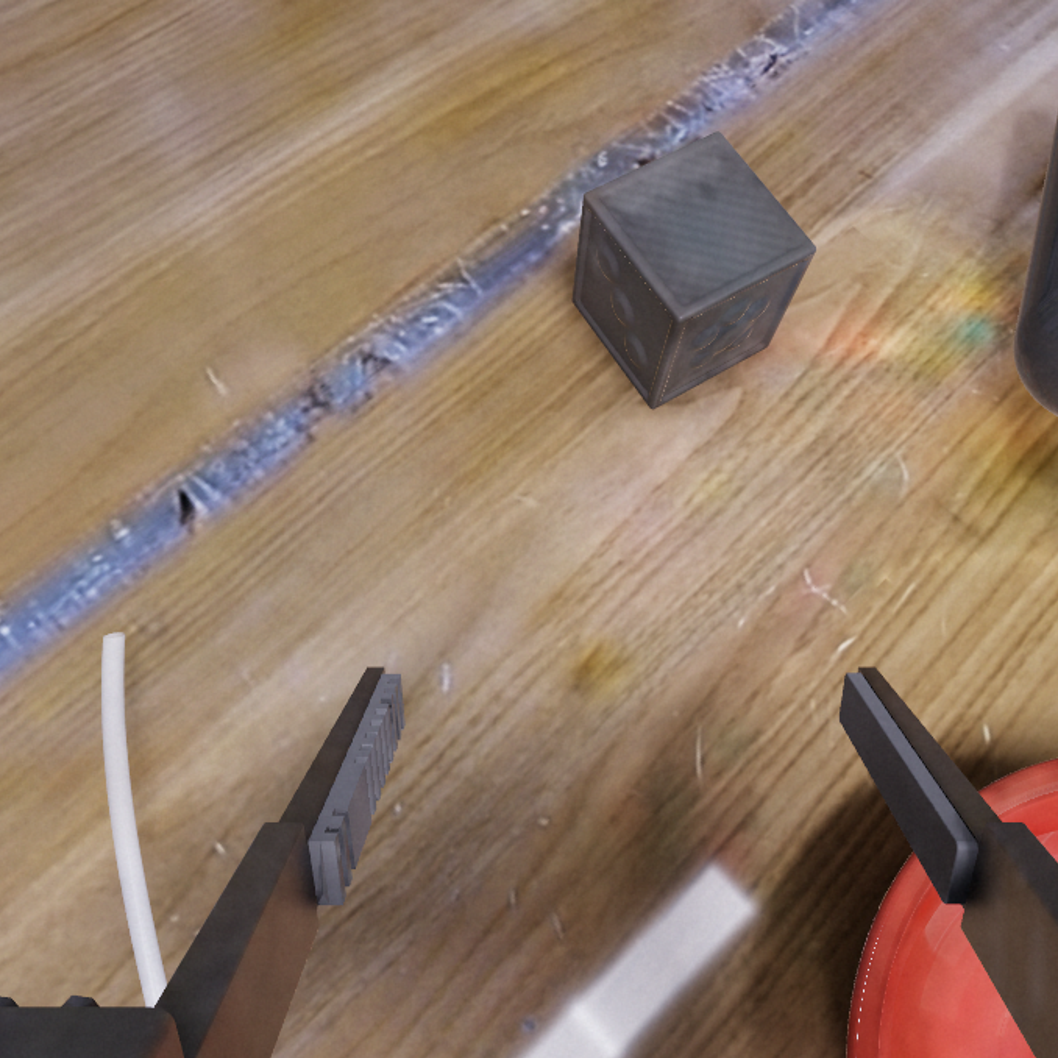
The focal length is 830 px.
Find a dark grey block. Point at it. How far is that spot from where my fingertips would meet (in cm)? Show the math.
Where the fingertips would meet: at (620, 695), depth ~ 17.4 cm
Dark grey block: at (688, 286), depth ~ 25.8 cm
Ahead = object depth - fingertip depth = 25.8 - 17.4 = 8.4 cm
Right of the fingertips ~ 2.6 cm
Down from the fingertips ~ -11.7 cm
Straight-line distance = sqrt(ahead**2 + right**2 + down**2) = sqrt(8.4**2 + 2.6**2 + (-11.7)**2) = 14.6 cm
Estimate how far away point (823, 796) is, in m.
0.267
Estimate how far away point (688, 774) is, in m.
0.266
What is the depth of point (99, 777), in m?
0.253
